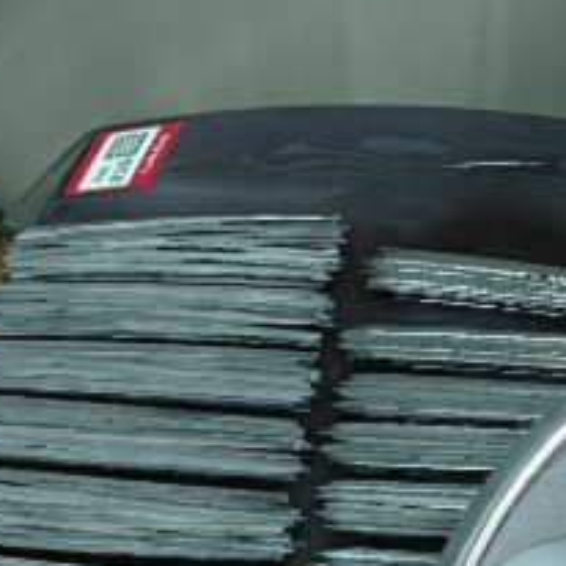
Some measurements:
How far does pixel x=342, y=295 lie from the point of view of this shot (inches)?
15.8
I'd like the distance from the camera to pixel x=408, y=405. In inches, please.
12.5
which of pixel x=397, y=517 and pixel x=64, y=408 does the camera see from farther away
pixel x=64, y=408
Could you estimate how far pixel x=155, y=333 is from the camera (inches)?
16.2
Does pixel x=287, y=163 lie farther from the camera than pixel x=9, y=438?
Yes.
